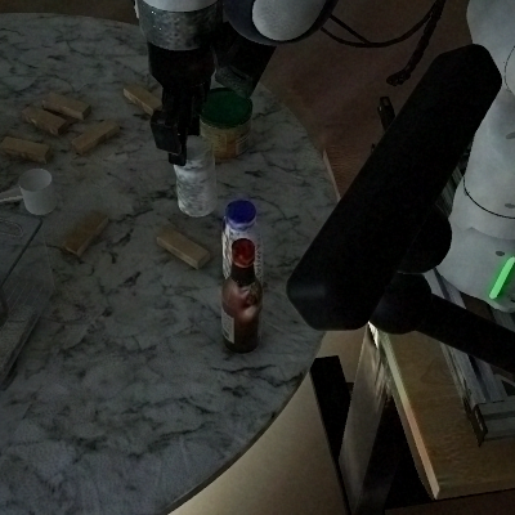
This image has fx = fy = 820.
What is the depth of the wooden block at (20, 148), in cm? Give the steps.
Real size: about 8.0 cm
Edges: (0, 144), (51, 155)
Apparent size = sqrt((51 - 0)^2 + (155 - 144)^2) = 52 px
Depth = focal length * real size / apparent size = 820 * 8.0 / 52 = 126.2 cm
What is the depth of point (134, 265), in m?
1.11
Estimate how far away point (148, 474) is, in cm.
91.5
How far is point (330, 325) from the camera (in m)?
0.33
